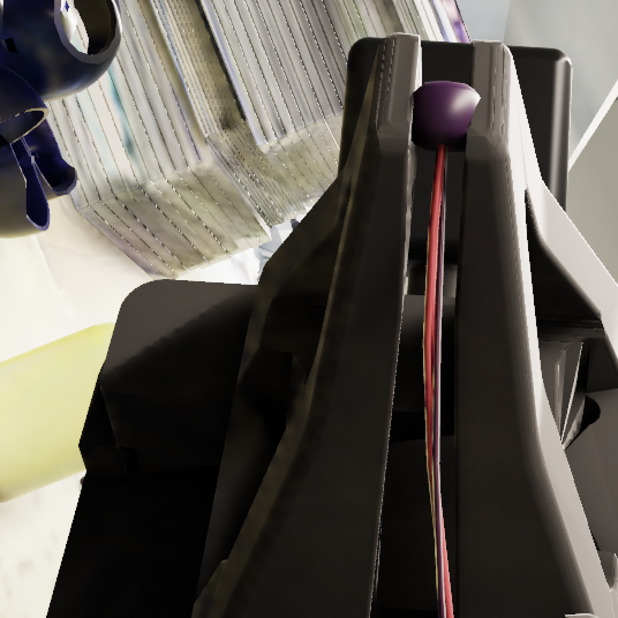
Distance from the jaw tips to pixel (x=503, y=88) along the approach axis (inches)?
0.8 inches

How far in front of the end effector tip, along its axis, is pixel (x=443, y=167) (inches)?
0.6 inches

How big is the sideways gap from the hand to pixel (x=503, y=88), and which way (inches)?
0.2 inches to the right

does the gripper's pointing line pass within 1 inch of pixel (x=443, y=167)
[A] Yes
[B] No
B

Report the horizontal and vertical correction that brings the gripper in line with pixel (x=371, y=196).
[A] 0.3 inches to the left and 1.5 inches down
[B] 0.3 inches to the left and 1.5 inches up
B

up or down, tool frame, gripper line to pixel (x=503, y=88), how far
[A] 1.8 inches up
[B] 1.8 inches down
A

